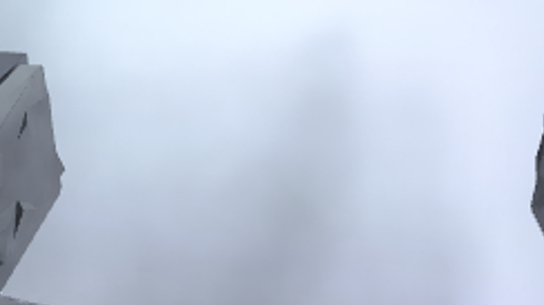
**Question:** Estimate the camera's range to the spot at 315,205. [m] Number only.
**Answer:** 0.128

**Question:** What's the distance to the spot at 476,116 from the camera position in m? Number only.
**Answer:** 0.126

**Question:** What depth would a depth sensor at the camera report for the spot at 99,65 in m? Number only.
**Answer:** 0.129

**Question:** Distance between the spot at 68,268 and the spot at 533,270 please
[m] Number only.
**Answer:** 0.087

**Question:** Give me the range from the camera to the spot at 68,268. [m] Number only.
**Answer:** 0.131

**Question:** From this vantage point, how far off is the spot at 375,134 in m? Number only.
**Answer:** 0.127

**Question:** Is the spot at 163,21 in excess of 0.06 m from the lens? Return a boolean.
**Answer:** True

